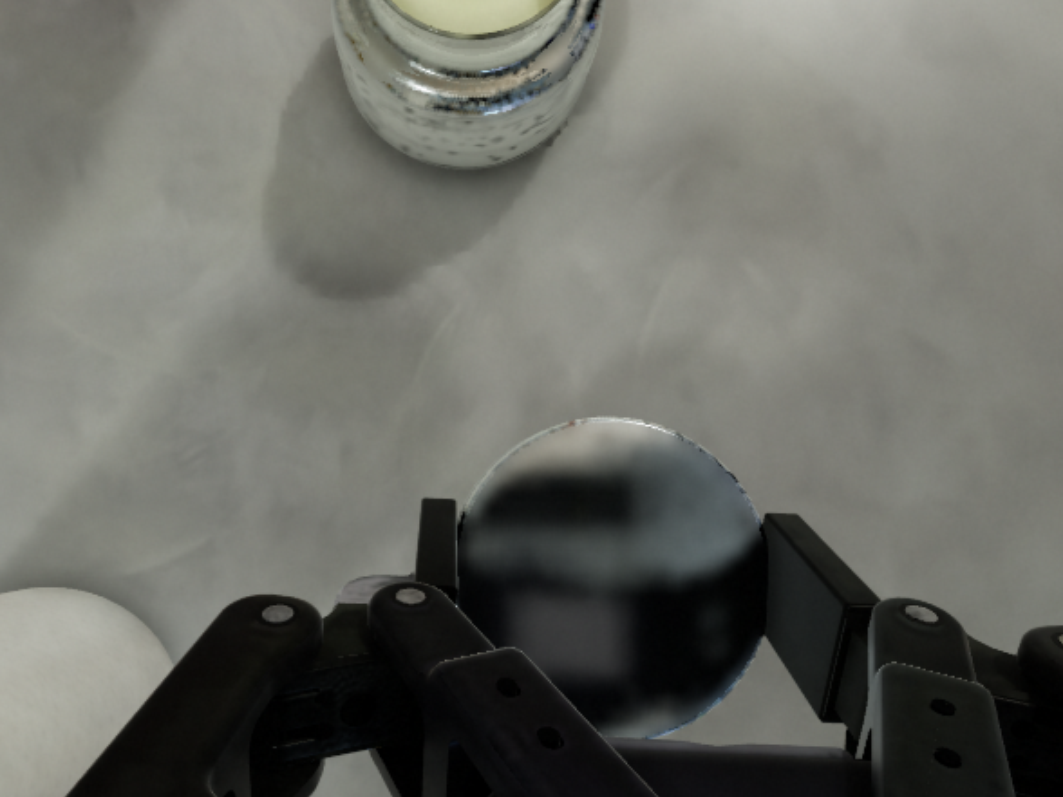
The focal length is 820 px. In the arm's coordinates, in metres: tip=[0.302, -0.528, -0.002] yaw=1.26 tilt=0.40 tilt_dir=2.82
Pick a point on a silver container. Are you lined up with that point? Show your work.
Silver container: at (458, 2)
Spot straight below the gripper: (546, 523)
Offset right in the picture ≈ -0.035 m
Offset up in the picture ≈ 0.142 m
Picture right, in the arm's axes = (cos(yaw), sin(yaw)) = (cos(1.26), sin(1.26)) = (0.306, 0.952)
Picture up, in the arm's axes = (-sin(yaw), cos(yaw)) = (-0.952, 0.306)
Move = offset right × picture right + offset up × picture up = -0.035 × (0.306, 0.952) + 0.142 × (-0.952, 0.306) = (-0.146, 0.010) m
Target = tip + move = (0.302, -0.528) + (-0.146, 0.010) = (0.156, -0.518) m
Length of the move = √((-0.146)² + 0.010²) = 0.146 m
Lined up (within 0.02 m)? 0.146 ≥ 0.02, so no
